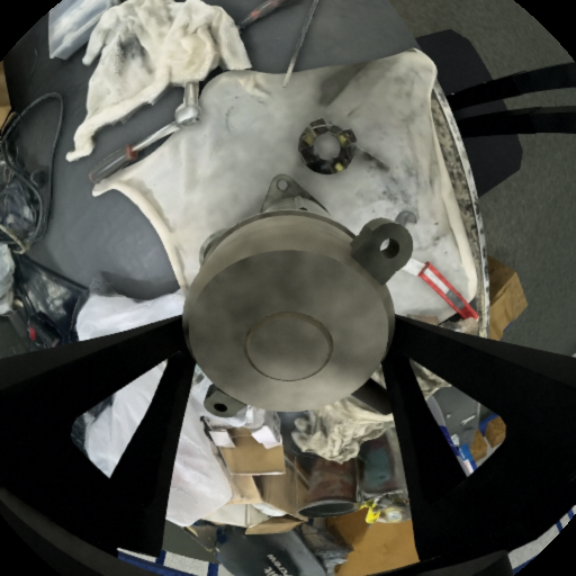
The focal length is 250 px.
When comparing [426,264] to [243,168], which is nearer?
[243,168]

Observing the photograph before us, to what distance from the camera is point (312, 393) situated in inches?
3.00

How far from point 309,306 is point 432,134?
25.2 cm

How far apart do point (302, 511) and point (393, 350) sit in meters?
0.498

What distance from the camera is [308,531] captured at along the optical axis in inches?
15.09

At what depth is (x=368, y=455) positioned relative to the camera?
359 millimetres

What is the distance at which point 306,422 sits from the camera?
0.358 m

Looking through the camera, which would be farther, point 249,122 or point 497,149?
point 497,149

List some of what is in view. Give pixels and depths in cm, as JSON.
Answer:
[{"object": "red utility knife", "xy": [462, 309], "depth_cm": 27.5}, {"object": "white rag", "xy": [165, 34], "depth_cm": 12.9}, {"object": "grey metal end cap", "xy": [280, 278], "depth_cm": 5.9}, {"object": "dark brush holder", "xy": [335, 128], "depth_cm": 19.9}, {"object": "small open cardboard box", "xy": [254, 456], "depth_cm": 31.3}]

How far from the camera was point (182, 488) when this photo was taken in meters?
0.244

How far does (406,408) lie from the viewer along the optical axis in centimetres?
6.2

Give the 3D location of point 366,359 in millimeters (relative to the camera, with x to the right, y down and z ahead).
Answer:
(23, 21, 70)

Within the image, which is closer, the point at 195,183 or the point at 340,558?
the point at 195,183

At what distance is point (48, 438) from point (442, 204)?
31.3 centimetres

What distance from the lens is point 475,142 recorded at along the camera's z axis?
1.973 ft

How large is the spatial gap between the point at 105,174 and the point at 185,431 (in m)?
0.306

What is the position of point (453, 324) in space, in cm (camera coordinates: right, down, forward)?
(20.9, 4.6, 26.8)

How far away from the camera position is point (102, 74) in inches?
5.10
